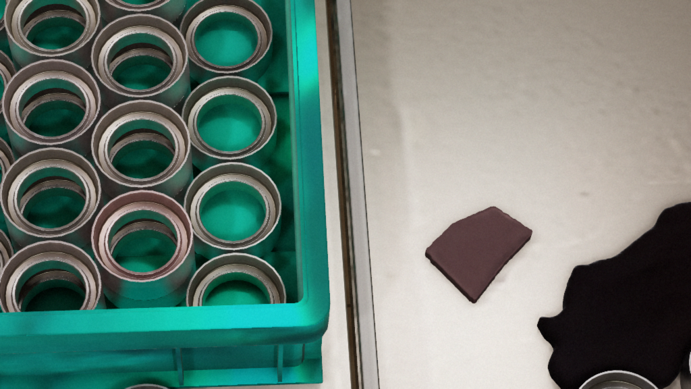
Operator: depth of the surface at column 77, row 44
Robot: Depth: 1.34 m.
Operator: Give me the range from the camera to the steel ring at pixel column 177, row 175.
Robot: Close to 1.29 m.
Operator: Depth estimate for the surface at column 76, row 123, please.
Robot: That's 1.37 m.
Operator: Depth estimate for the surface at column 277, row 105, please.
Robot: Estimated at 1.38 m.
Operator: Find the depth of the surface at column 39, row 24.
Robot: The camera is 1.38 m from the surface at column 39, row 24.
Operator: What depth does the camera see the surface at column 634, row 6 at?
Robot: That's 1.44 m.
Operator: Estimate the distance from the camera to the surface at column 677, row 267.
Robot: Roughly 1.32 m.
